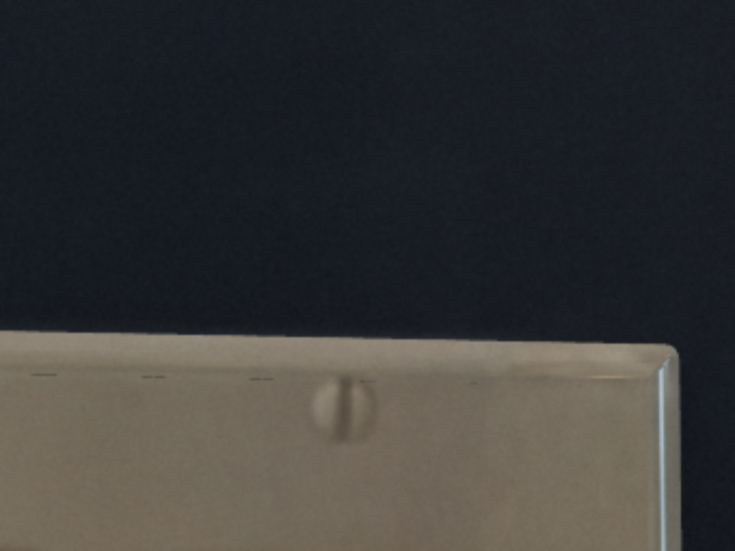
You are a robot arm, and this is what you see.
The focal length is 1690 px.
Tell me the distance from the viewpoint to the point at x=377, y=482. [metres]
About 0.170 m.
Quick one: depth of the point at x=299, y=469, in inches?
About 6.7 in.
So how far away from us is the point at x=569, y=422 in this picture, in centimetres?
About 17.1 cm.
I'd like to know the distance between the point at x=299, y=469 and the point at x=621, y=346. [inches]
About 1.4 in.
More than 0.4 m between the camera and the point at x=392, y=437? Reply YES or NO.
NO.
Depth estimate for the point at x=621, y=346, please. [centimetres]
About 17.7 cm.
